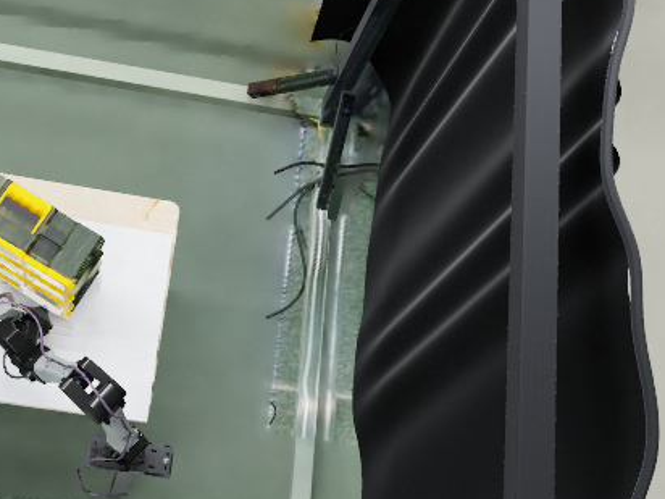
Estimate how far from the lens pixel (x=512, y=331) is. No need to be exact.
~2.0 m.
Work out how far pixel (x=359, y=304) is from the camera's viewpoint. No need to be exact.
~4.0 m.
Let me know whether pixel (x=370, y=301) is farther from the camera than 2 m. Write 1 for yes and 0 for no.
1
